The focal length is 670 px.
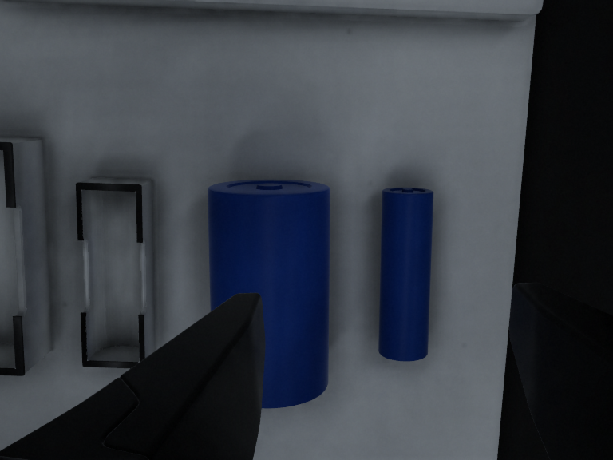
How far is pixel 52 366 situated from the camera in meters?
0.216

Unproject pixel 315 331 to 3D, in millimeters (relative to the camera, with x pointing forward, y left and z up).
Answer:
(182, -3, -27)

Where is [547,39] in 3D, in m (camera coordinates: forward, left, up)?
(0.199, -0.072, 0.057)

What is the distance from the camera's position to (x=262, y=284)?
0.569 feet

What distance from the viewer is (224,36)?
19.5 centimetres

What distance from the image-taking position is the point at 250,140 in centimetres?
20.0

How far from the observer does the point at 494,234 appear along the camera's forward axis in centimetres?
20.2

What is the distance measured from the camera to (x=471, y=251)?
0.204 metres

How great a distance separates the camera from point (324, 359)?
0.188 m

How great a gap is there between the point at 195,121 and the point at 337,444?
11.1 centimetres

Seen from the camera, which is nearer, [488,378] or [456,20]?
[456,20]

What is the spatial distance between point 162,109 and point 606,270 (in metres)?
0.147

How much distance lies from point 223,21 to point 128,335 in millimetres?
99

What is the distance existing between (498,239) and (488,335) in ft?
0.100

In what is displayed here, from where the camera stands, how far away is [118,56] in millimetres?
197

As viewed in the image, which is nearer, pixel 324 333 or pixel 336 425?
pixel 324 333
